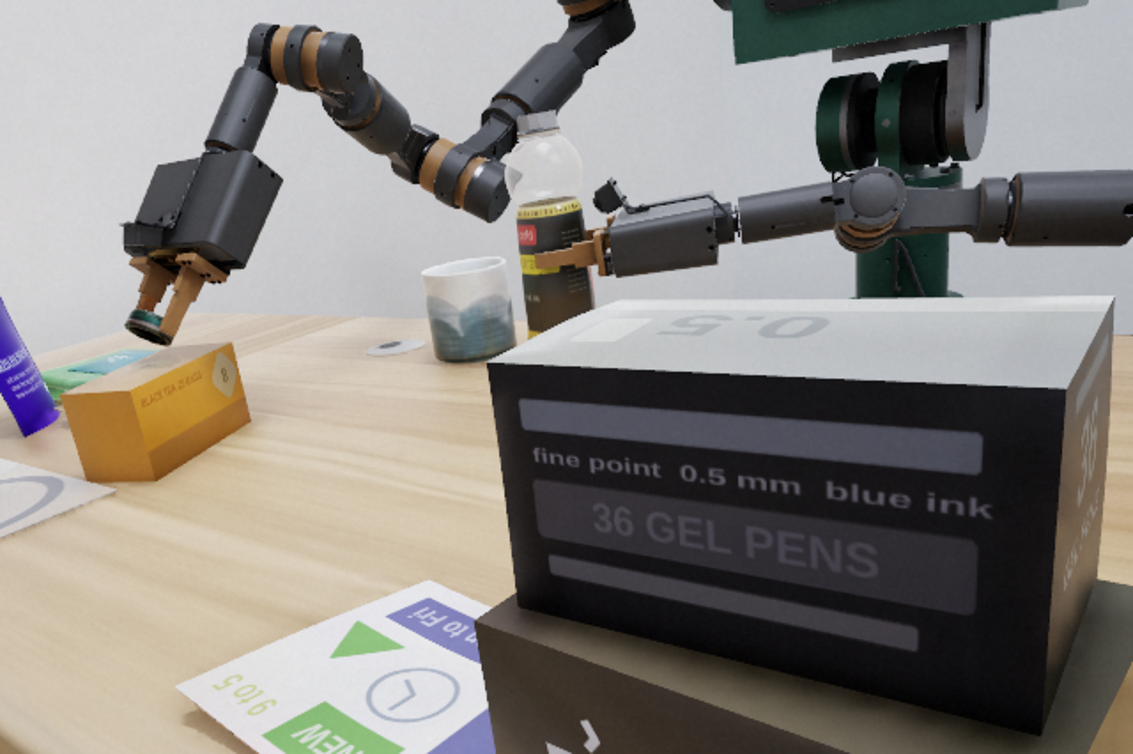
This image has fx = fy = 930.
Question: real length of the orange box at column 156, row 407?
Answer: about 16.1 centimetres

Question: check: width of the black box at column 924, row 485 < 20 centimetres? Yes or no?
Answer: yes

